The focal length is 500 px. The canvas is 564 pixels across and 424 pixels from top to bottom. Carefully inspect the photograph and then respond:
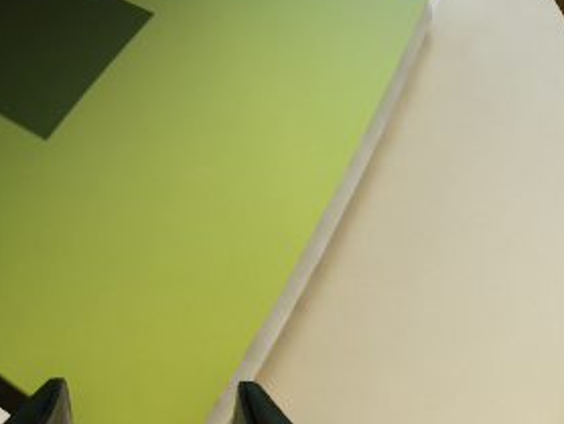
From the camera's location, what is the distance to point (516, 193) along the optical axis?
0.254 meters

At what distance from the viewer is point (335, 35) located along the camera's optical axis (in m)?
0.181

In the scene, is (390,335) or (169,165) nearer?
(169,165)

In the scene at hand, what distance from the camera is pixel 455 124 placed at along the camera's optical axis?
25.9 cm

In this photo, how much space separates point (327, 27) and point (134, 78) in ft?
0.246

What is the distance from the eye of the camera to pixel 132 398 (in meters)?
0.121

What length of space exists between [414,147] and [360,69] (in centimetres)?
8.1

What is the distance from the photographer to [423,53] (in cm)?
27.3

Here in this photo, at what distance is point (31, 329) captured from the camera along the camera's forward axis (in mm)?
121

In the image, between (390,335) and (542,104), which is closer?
(390,335)

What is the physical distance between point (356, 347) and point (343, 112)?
0.097 meters

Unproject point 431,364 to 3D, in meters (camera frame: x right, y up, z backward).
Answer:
(0.068, -0.065, -0.209)

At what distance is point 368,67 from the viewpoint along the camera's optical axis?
0.585 feet

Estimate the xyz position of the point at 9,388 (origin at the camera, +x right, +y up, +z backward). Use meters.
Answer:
(-0.072, -0.047, -0.114)

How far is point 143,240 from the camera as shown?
0.449 ft

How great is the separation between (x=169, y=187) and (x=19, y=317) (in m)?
0.057

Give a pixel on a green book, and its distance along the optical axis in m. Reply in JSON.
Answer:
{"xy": [165, 65], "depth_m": 0.159}
